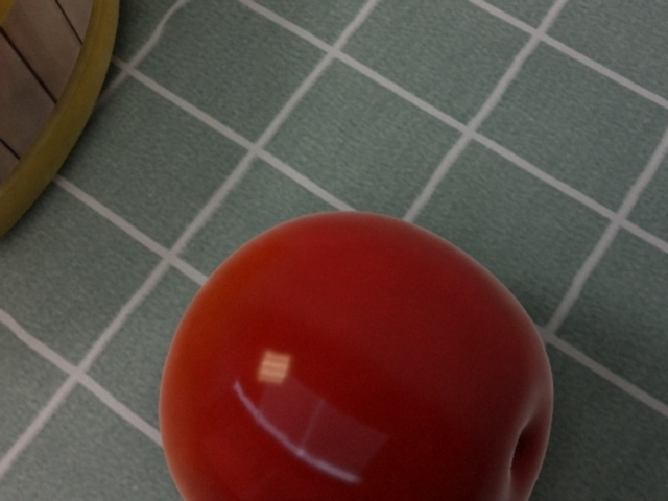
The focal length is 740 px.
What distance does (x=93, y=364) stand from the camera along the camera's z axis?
19.3 cm

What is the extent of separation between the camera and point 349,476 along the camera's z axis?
11.3 cm

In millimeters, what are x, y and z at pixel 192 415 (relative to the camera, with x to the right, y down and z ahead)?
(-24, 28, 125)

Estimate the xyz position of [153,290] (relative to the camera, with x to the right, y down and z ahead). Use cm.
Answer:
(-4.8, 1.1, 19.9)

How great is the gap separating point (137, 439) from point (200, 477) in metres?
0.069

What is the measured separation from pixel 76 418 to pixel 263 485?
9.1 cm

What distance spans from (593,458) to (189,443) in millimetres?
107

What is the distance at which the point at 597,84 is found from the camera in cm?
21.5

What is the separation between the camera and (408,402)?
0.370ft

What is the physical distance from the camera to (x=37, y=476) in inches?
7.27

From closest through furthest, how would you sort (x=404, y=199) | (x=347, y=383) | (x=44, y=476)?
(x=347, y=383), (x=44, y=476), (x=404, y=199)

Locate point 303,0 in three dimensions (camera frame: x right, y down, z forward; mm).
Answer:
(-9, -76, 227)

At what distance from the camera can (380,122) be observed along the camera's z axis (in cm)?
21.3

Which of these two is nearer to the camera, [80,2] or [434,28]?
[80,2]

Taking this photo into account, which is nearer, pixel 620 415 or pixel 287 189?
pixel 620 415

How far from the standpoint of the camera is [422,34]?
22.2cm

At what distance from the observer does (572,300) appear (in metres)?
0.195

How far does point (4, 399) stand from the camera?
191 millimetres

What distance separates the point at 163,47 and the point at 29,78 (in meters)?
0.049

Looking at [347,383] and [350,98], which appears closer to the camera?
[347,383]

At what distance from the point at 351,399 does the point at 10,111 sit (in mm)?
122

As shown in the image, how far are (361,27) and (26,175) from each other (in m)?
0.105

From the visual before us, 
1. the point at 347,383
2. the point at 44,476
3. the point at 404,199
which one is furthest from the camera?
the point at 404,199
